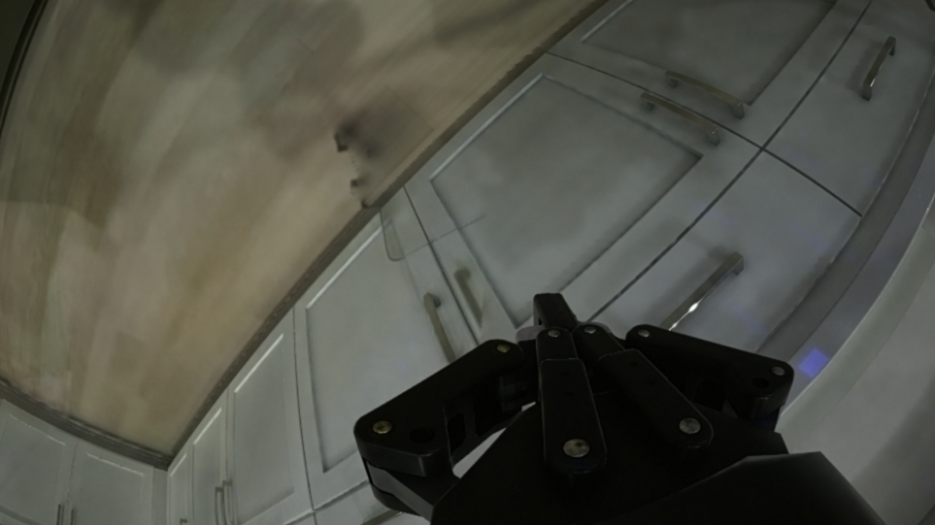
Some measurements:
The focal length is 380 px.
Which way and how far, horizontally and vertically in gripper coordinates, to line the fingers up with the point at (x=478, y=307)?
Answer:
2.0 centimeters to the left, 16.2 centimeters down
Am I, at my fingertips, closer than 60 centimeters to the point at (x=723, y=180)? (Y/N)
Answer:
Y
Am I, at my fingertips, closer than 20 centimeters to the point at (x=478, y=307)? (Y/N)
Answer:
N
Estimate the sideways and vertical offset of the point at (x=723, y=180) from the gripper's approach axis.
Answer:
29.5 centimeters to the right, 5.0 centimeters up
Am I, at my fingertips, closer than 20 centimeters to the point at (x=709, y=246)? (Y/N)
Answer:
N
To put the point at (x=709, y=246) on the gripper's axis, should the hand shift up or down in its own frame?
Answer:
down
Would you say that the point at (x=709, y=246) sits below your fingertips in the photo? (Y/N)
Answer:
N
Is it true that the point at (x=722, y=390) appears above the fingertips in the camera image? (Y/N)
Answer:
N
